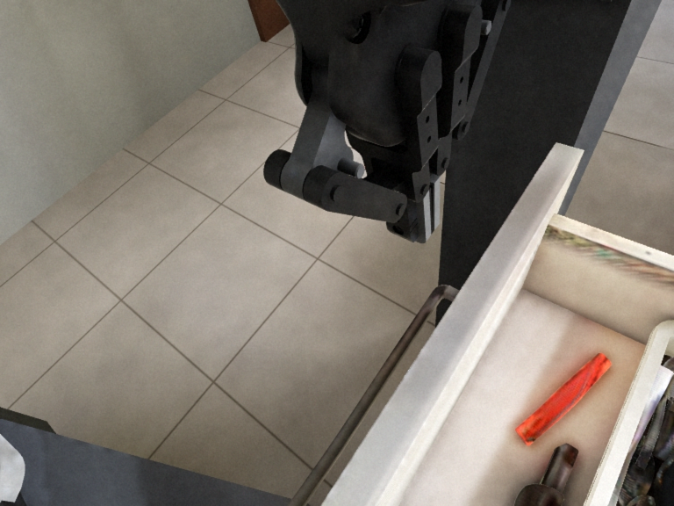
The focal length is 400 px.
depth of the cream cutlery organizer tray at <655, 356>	10.2in
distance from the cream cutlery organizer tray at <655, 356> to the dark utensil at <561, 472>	3.8in
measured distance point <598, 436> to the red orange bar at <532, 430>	1.7in
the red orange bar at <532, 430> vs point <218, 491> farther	Point <218, 491>
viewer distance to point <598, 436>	10.9in
